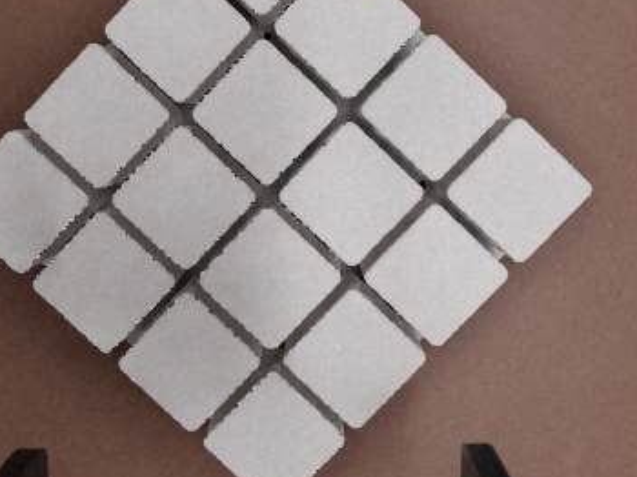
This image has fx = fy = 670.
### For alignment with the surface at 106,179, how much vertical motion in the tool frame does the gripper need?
Target offset 0.062 m up.

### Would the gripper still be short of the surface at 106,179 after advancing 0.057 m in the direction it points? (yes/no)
No.

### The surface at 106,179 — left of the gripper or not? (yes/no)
Yes.

